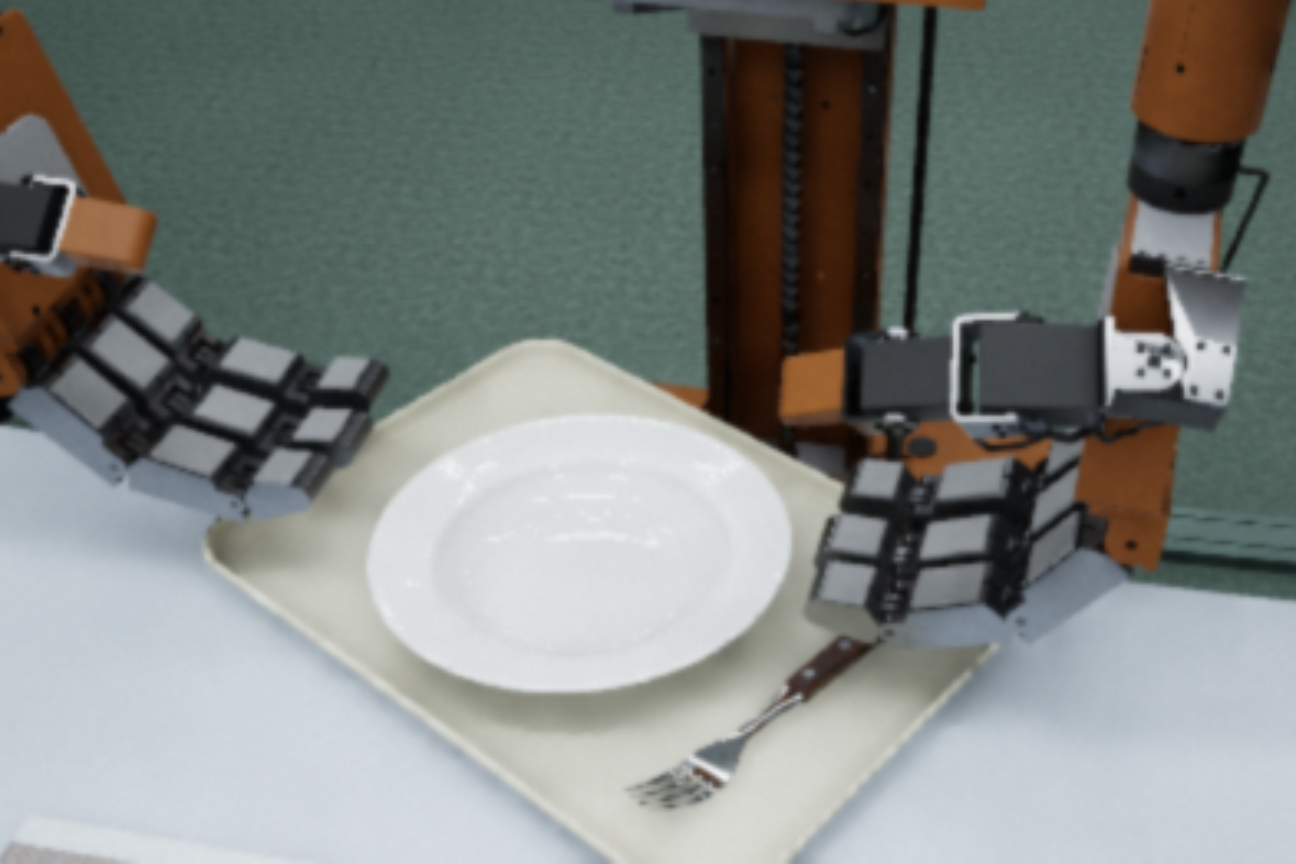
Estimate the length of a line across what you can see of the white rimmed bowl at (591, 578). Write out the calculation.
Real span ≈ 21.1 cm
Edge pixels: (369, 554), (790, 554)
Apparent span = 790 - 369 = 421 px
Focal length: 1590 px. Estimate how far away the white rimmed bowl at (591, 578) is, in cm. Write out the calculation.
Depth = focal length · real span / apparent span = 1590 · 21.1 / 421 = 79.7 cm
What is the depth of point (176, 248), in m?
2.35
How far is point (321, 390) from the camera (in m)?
0.85
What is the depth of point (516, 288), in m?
2.28
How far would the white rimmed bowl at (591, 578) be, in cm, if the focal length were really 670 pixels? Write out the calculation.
Depth = focal length · real span / apparent span = 670 · 21.1 / 421 = 33.6 cm
